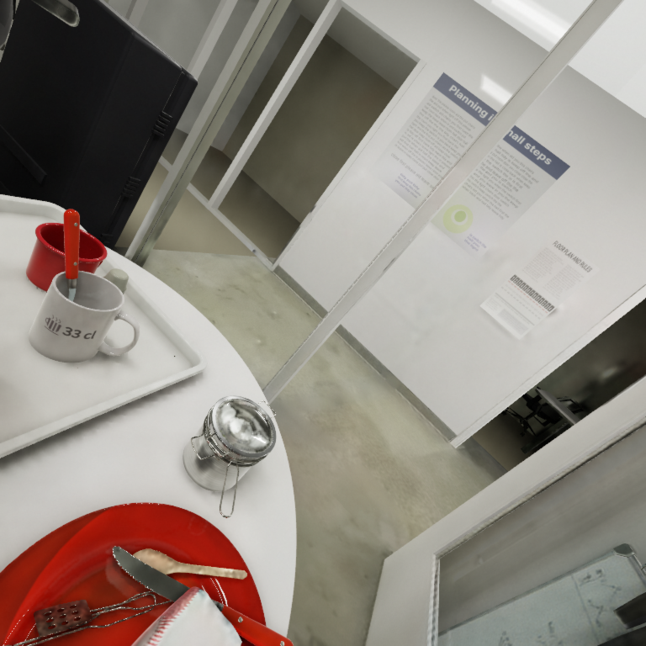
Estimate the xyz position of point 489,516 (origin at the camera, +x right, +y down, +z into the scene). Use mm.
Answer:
(587, 686, 1206)

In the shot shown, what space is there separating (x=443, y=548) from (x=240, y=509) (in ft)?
3.81

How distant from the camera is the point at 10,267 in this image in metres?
0.51

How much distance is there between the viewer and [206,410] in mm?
557

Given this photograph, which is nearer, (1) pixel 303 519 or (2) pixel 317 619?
(2) pixel 317 619

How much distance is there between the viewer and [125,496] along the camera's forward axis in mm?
387

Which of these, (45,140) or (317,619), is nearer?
(317,619)

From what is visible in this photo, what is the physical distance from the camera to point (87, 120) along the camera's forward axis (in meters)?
1.33

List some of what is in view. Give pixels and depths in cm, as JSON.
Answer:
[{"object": "white printed mug", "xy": [92, 313], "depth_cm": 42.5}, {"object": "red handled knife", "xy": [156, 581], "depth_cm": 33.0}, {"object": "slotted turner", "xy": [83, 615], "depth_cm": 28.6}, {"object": "wooden spoon", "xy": [162, 560], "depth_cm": 35.2}, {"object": "red utensil", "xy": [74, 225], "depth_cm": 42.1}]

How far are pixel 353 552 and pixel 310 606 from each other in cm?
34.4

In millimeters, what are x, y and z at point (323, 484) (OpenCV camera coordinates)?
(2, 795, 1683)

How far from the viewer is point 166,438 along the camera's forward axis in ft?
1.55

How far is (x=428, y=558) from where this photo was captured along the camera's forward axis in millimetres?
1293

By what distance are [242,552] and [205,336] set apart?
405 millimetres

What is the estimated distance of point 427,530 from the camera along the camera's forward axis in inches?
57.32

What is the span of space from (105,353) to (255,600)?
0.37 metres

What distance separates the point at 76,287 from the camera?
17.84 inches

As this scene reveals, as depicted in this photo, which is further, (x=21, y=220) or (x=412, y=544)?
(x=412, y=544)
